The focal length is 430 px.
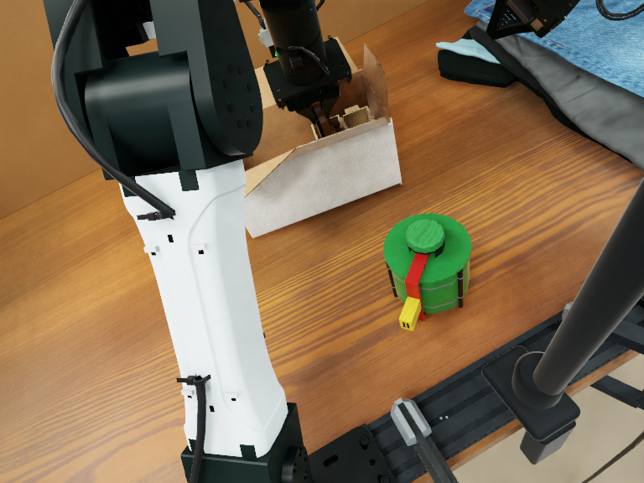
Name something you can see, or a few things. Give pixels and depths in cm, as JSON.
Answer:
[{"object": "black clothing", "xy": [476, 70], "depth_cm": 74.7}, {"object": "light blue cloth", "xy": [464, 45], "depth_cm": 78.7}, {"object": "yellow block", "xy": [413, 310], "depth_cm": 45.7}]

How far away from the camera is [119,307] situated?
2.118 ft

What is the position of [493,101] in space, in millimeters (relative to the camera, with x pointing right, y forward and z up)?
(286, 714, 234)

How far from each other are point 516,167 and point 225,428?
0.528 metres

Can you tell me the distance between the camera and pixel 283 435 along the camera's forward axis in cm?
30.8

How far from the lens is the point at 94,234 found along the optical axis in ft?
2.530

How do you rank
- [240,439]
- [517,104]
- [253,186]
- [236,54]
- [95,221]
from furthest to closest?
1. [95,221]
2. [517,104]
3. [253,186]
4. [240,439]
5. [236,54]

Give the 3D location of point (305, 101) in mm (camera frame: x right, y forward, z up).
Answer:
(-21, 544, 177)

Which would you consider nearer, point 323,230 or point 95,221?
point 323,230

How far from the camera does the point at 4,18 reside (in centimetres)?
68.5

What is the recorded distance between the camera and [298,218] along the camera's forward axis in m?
0.650

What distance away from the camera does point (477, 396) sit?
1.401 ft

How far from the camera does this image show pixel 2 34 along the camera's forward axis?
0.696m

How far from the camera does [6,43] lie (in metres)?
0.705

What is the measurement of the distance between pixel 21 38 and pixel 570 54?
883mm

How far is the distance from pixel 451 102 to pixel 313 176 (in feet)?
1.029

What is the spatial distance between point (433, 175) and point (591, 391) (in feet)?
2.664

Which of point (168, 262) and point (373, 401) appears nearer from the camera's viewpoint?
point (168, 262)
